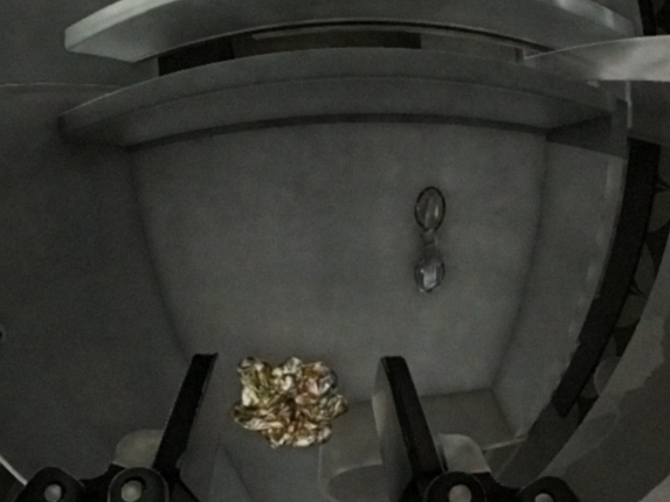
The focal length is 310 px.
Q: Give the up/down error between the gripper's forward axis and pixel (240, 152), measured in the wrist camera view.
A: 1.7 inches up
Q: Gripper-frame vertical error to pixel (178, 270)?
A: 2.0 inches down
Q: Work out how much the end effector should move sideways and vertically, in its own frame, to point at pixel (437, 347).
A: 4.8 inches right, 4.8 inches down
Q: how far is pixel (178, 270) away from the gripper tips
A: approximately 7.6 inches
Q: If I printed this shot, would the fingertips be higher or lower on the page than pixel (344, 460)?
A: higher
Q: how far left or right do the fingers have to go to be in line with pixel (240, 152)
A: 1.7 inches left
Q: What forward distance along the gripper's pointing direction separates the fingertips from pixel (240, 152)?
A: approximately 6.1 inches
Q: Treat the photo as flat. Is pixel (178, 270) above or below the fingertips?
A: above
